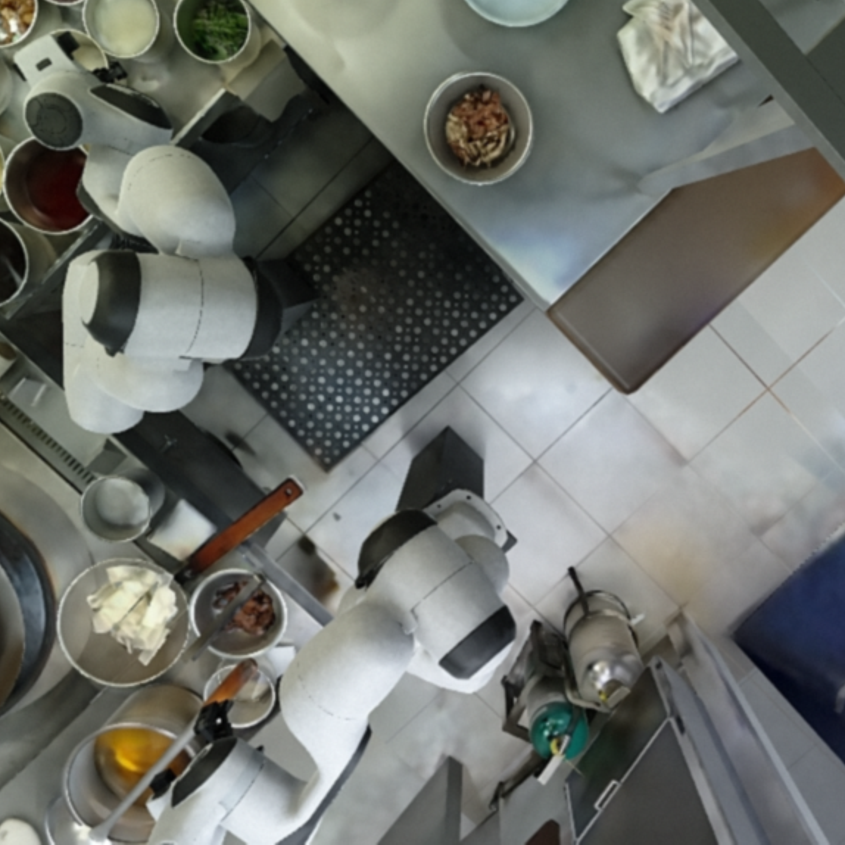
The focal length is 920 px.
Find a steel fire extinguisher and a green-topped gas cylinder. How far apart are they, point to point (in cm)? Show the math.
Steel fire extinguisher: pixel (607, 657), depth: about 219.1 cm
Green-topped gas cylinder: pixel (545, 711), depth: about 221.4 cm
Gap across the image: about 20.1 cm
Depth gap = 221.4 - 219.1 = 2.3 cm
Distance = sqrt(gap across the image^2 + depth gap^2) = sqrt(20.1^2 + 2.3^2) = 20.2 cm
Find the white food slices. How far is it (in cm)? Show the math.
Position in the image: (134, 592)
Edges: (104, 584), (166, 624)
Size in the image = sqrt((166 - 104)^2 + (624 - 584)^2) = 74 px
Physical size: about 13.6 cm
Depth = focal length * physical size / size in the image = 920 * 13.6 / 74 = 169.1 cm
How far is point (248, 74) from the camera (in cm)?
162.3
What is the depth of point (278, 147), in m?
2.355
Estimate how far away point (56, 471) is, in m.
1.760
